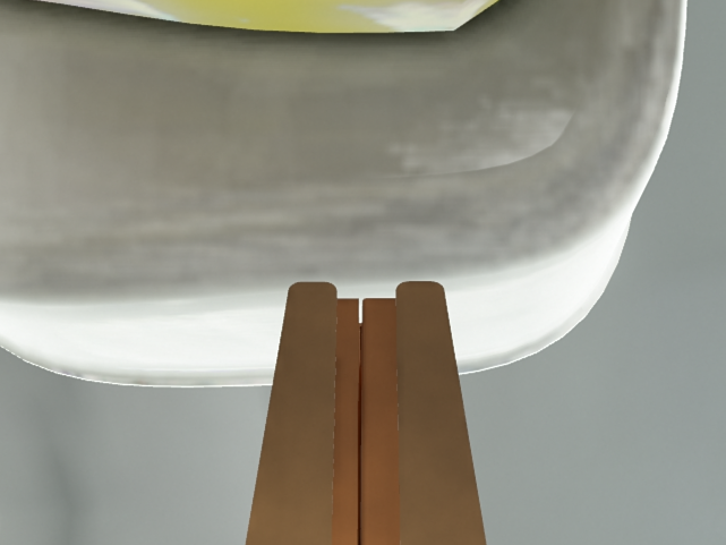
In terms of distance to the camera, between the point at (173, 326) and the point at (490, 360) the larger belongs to the point at (490, 360).
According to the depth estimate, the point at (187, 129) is 17.9 centimeters from the camera.
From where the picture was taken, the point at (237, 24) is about 17.4 centimeters away.
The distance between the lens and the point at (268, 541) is 10.6 centimeters.
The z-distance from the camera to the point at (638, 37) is 18.0 centimeters.
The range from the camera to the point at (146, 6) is 17.2 centimeters.
